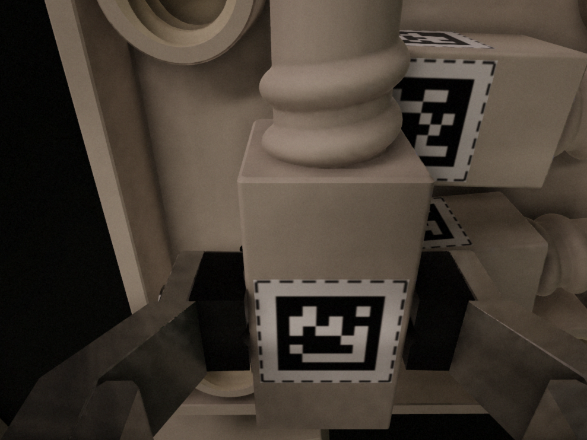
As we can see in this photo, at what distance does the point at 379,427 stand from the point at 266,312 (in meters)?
0.042

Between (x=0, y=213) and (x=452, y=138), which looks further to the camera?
(x=0, y=213)

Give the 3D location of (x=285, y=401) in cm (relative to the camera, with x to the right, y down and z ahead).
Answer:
(-0.2, 3.9, 9.0)

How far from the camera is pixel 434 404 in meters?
0.148

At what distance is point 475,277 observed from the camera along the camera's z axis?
2.99 inches

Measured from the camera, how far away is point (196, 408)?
0.490 ft

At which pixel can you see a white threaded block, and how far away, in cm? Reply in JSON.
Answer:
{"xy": [335, 254], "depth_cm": 7.0}

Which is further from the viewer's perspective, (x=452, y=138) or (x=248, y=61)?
(x=248, y=61)

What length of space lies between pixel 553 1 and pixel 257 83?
78mm

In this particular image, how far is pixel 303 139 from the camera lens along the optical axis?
0.065 metres

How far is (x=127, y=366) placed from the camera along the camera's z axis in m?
0.060

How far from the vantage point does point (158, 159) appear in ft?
0.419

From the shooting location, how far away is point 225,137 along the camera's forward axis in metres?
0.124

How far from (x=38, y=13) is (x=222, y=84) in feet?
0.171

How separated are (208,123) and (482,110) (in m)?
0.073

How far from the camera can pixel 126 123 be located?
0.109 meters

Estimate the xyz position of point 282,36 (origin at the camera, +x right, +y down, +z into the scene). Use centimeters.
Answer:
(-0.2, -2.7, 6.1)

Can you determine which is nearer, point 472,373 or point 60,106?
point 472,373
